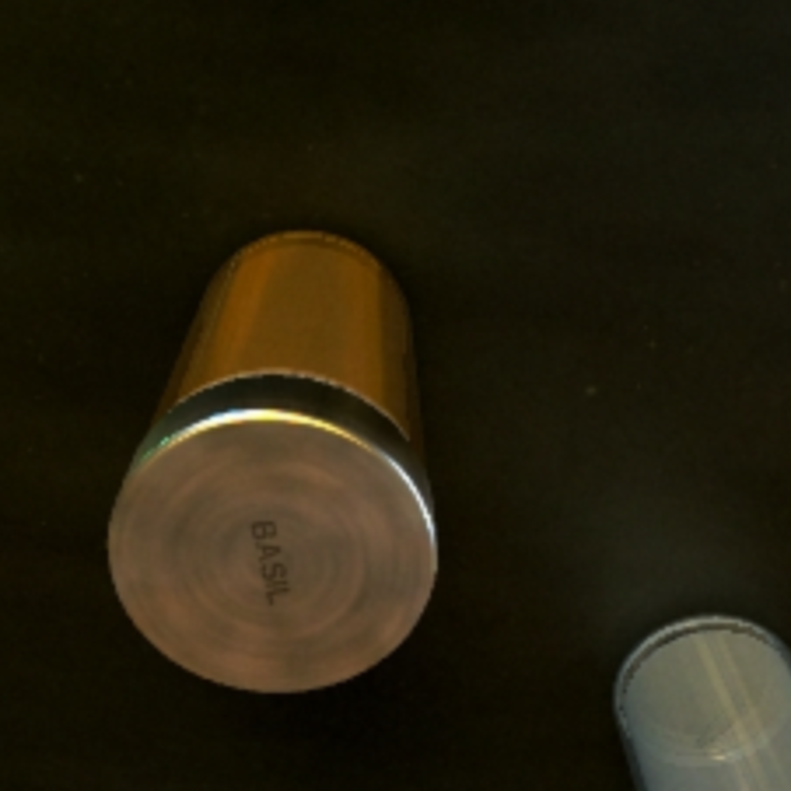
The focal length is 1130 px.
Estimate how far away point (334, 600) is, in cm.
15.4
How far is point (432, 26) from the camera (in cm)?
21.3
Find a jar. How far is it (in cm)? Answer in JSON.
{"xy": [351, 309], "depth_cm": 18.8}
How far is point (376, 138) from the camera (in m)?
0.221
